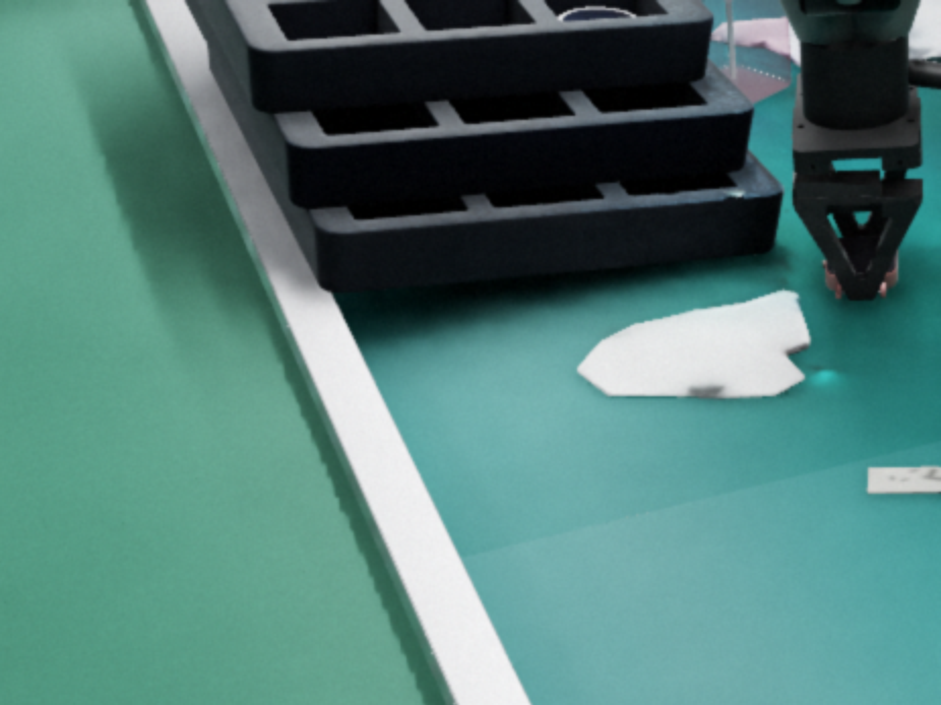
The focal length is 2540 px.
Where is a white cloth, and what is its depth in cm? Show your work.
Position in the image: (665, 368)
Opposite edges: (593, 385), (808, 336)
Apparent size = sqrt((808 - 593)^2 + (385 - 336)^2) = 221 px
Physical size: about 12.0 cm
Distance from the camera = focal length * physical size / apparent size = 2540 * 12.0 / 221 = 137.9 cm
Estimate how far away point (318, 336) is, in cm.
135.7
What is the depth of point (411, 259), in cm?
139.0
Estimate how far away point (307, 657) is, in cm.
114.4
